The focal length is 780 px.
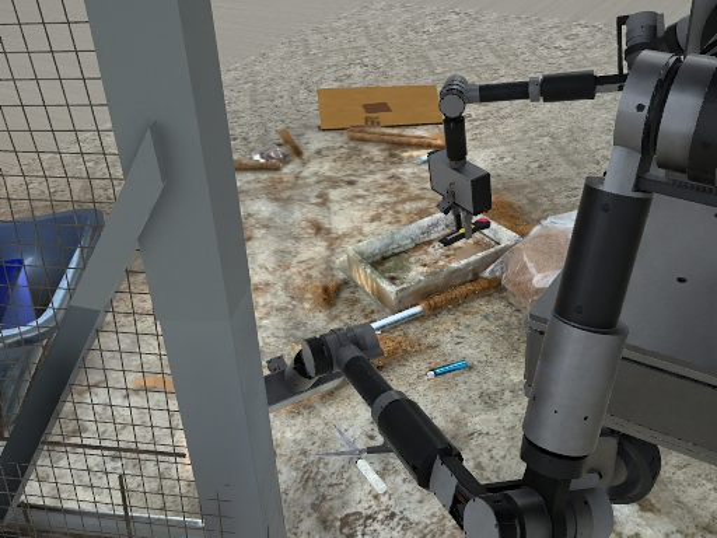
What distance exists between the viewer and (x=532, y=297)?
1516 mm

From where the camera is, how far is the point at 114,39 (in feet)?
2.033

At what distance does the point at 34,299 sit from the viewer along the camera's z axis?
66.75 inches

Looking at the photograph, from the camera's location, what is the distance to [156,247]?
0.719m

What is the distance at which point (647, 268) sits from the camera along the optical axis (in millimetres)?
1027

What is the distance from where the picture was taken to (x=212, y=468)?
86.6 centimetres

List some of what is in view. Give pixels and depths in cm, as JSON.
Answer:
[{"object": "metal mesh gate", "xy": [181, 87], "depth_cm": 63.6}, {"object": "partly wrapped pipe", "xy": [468, 287], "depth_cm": 162.2}]

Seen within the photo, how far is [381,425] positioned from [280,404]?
0.302 metres

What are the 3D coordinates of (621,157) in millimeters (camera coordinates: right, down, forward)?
(204, -86, 602)

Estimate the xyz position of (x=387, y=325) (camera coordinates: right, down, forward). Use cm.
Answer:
(5.8, 11.4, 156.6)

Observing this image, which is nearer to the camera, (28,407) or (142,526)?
(28,407)

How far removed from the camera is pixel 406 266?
1.724 meters

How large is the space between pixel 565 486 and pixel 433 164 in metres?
1.006

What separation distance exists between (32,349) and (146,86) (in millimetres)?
785

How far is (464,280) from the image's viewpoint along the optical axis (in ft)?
5.397

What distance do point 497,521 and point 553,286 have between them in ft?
1.337

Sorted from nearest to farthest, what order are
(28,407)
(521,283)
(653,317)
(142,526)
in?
(28,407)
(653,317)
(142,526)
(521,283)

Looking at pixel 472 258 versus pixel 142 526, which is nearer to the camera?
pixel 142 526
